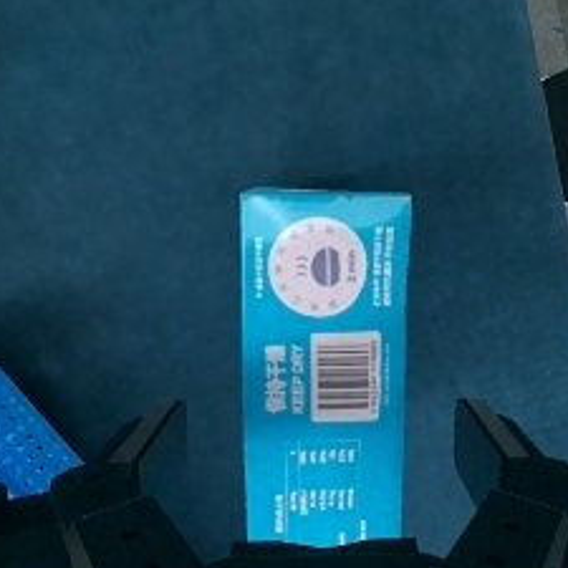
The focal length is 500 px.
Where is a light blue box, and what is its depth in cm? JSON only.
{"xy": [329, 369], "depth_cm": 15.8}
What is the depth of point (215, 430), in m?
0.329
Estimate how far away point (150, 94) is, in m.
0.289
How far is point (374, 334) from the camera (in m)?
0.158
